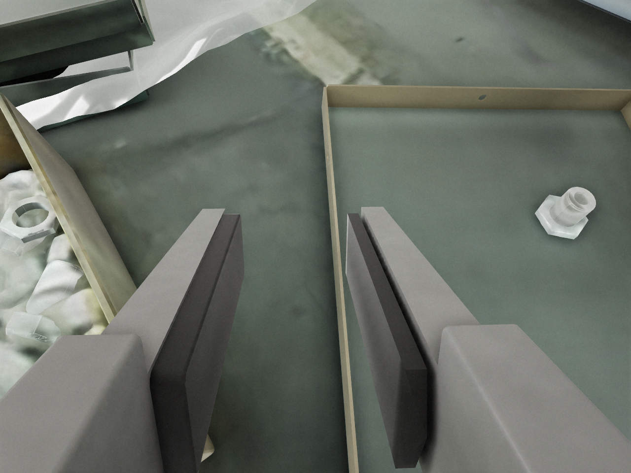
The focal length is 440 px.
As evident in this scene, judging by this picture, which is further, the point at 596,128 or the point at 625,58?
the point at 625,58

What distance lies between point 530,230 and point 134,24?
0.17 meters

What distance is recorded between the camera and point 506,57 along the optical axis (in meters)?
0.23

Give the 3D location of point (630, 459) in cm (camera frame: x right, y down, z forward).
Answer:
(1.8, 1.3, 2.4)

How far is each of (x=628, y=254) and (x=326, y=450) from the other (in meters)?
0.14

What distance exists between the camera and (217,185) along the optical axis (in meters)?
0.19

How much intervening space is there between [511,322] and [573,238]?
4.5 centimetres

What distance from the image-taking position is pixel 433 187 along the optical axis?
18.0 cm

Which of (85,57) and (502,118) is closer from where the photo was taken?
(85,57)

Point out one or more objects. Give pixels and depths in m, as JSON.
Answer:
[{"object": "white fastener", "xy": [574, 211], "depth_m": 0.160}, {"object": "fastener box", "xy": [100, 270], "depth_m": 0.125}, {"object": "white nut", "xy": [23, 236], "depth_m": 0.144}]

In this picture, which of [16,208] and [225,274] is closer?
[225,274]

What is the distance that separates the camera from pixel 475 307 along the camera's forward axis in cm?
15.6

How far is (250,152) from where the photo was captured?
0.20m

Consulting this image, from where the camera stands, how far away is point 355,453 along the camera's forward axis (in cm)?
12.1

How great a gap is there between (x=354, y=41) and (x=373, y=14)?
26 millimetres

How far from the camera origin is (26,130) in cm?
14.7

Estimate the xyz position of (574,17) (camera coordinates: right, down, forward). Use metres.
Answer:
(0.150, -0.127, 0.252)

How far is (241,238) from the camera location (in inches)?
3.14
